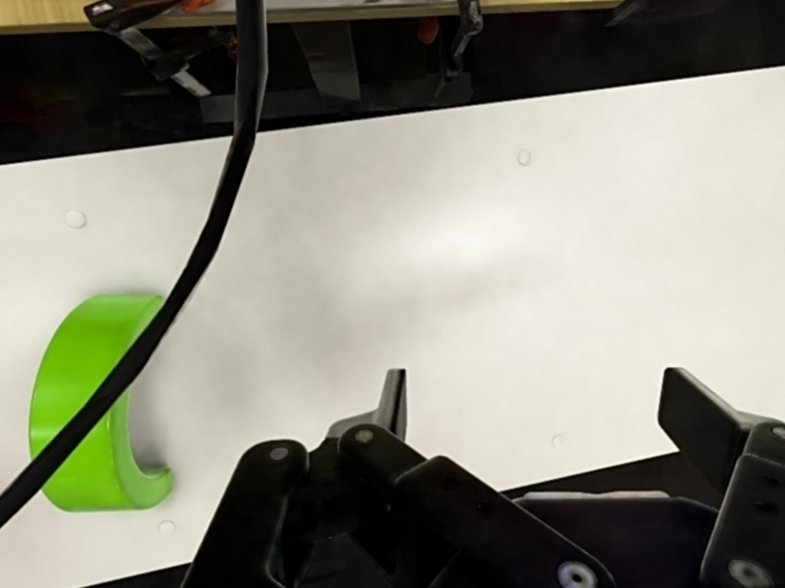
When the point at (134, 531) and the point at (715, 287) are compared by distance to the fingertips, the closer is the point at (715, 287).
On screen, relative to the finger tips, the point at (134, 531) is lower.
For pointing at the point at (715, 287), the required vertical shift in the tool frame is down.
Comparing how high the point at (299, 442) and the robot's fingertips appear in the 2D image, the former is lower.
